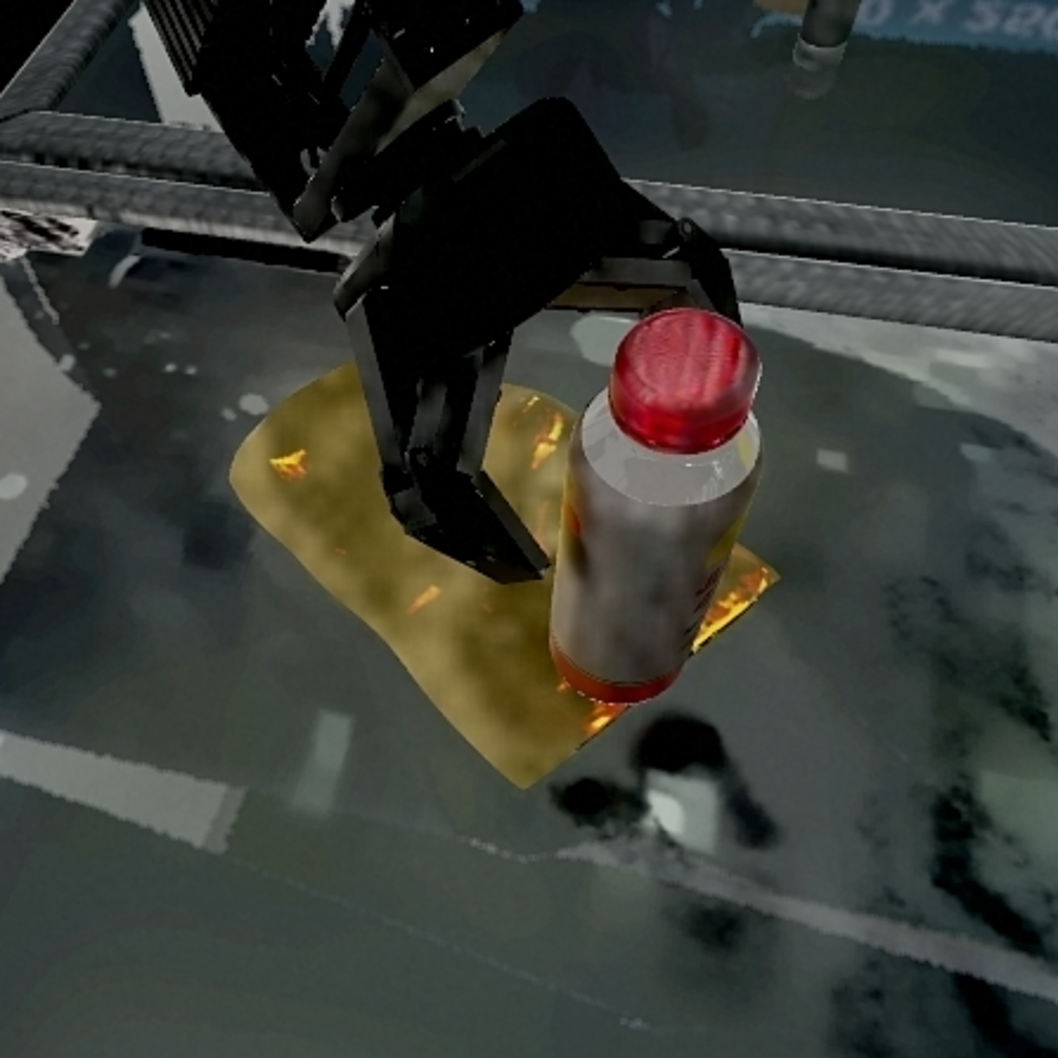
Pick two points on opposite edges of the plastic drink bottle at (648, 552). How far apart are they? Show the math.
True span: about 5.8 cm
Endpoints: (558, 536), (723, 566)
Span in pixels = sqrt((723 - 558)^2 + (566 - 536)^2) = 168 px
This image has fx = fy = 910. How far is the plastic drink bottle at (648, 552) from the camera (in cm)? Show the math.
Depth = focal length * true span / span in pixels = 910 * 5.8 / 168 = 31.4 cm
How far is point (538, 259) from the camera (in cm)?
26.9
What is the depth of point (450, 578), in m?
0.445
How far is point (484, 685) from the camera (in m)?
0.418
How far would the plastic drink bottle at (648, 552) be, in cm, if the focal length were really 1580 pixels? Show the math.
Depth = focal length * true span / span in pixels = 1580 * 5.8 / 168 = 54.5 cm
